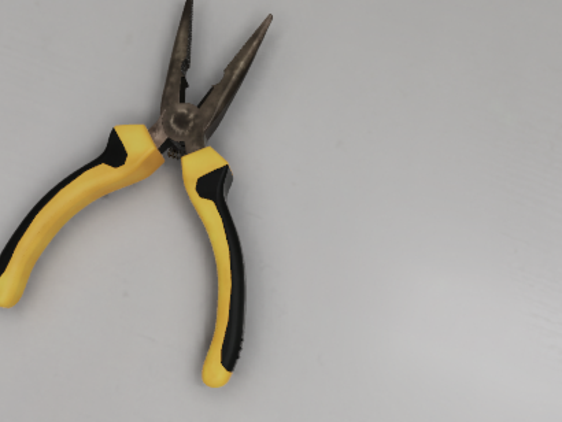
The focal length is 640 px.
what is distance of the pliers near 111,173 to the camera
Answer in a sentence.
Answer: It's about 0.255 m away.
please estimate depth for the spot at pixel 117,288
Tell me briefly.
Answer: Maybe 0.259 m.
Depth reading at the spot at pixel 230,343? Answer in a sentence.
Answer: It's about 0.237 m away.
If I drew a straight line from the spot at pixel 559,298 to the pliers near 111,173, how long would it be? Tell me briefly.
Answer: Straight line: 0.183 m.
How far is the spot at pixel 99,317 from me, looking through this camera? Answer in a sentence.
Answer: The camera is 0.256 m from the spot at pixel 99,317.
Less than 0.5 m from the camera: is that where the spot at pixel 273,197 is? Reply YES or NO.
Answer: YES
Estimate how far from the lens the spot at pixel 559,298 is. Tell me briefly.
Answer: About 0.251 m.
